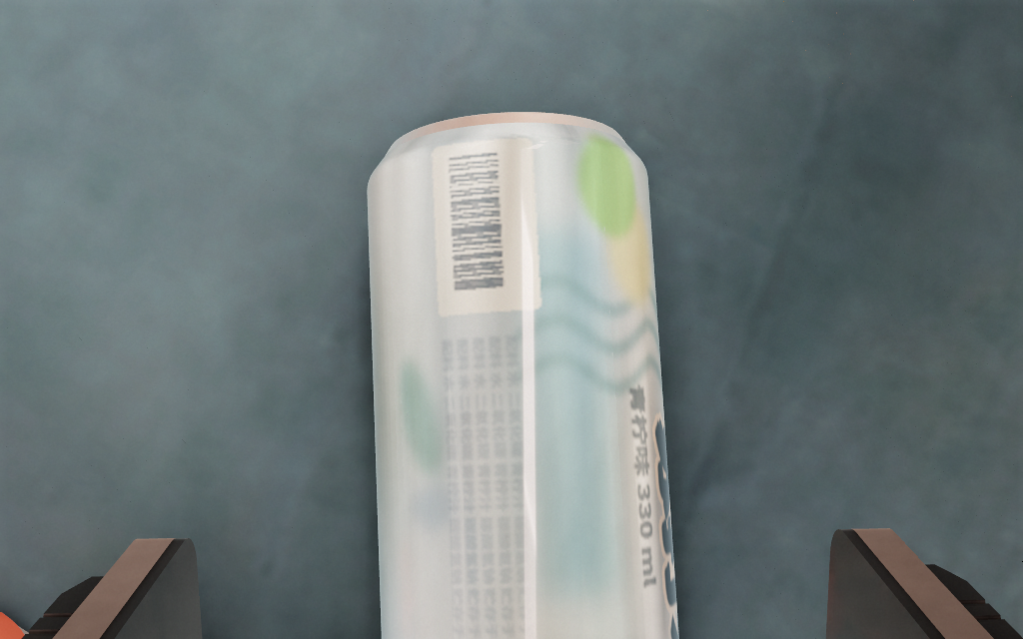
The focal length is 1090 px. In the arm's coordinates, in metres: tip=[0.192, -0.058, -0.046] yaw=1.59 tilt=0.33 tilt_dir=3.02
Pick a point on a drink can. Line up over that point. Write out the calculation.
Drink can: pixel (463, 392)
Going straight down, the gripper lands at: (502, 561)
Error right in the image ≈ -0.006 m
Error up in the image ≈ 0.029 m
Image right, in the arm's axes = (cos(yaw), sin(yaw)) = (cos(1.59), sin(1.59)) = (-0.019, 1.000)
Image up, in the arm's axes = (-sin(yaw), cos(yaw)) = (-1.000, -0.019)
Move = error right · image right + error up · image up = -0.006 · (-0.019, 1.000) + 0.029 · (-1.000, -0.019) = (-0.029, -0.007) m
Target = tip + move = (0.192, -0.058) + (-0.029, -0.007) = (0.163, -0.065) m
Distance to move = √((-0.029)² + (-0.007)²) = 0.030 m
Lined up before the move (within 0.02 m)? 0.030 ≥ 0.02, so no
